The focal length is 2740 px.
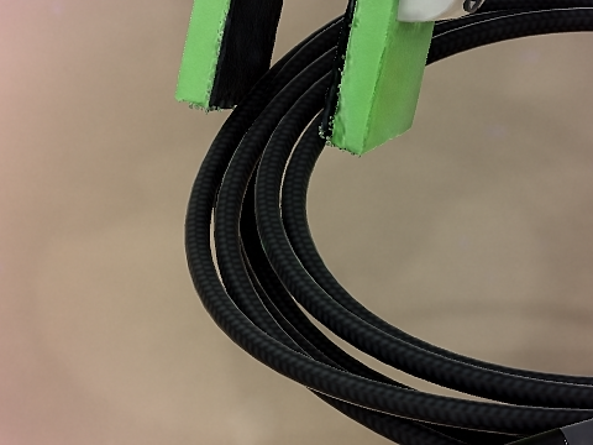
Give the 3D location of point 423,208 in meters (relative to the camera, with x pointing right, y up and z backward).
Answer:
(0.028, 0.003, -0.607)

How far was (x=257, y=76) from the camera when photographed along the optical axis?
0.53 m

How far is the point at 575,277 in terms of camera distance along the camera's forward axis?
1.919 feet

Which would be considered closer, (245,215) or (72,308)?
(245,215)

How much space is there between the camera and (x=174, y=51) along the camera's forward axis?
0.66m

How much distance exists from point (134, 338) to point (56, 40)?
11.7 centimetres

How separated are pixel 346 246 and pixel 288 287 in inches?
4.98

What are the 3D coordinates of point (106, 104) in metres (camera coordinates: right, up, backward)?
(-0.045, 0.028, -0.645)

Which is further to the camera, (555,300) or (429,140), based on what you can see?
(429,140)

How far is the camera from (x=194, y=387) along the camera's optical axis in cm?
56.2

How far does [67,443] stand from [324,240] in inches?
3.22

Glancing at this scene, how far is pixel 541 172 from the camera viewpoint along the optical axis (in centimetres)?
61.5

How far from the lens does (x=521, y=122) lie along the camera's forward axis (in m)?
0.63

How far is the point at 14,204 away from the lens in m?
0.62

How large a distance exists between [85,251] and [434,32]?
0.352 ft

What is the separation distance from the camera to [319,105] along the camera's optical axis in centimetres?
51.8

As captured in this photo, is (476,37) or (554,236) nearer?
(476,37)
